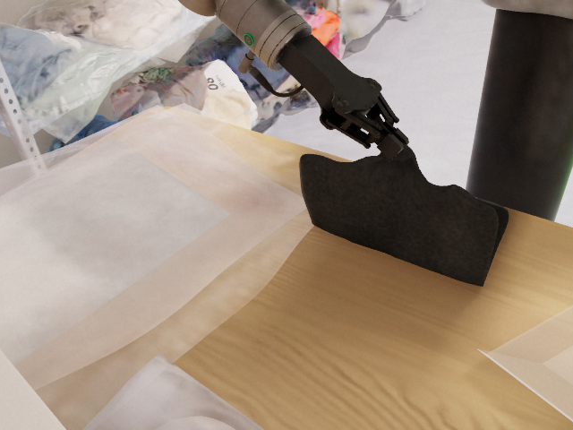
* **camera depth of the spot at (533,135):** 65.4 cm
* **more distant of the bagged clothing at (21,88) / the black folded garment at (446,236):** The bagged clothing
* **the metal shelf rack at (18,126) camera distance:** 118.8 cm
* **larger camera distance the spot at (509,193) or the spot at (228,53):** The spot at (228,53)
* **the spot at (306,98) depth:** 215.5 cm
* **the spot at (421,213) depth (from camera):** 54.2 cm
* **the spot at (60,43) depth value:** 130.2 cm
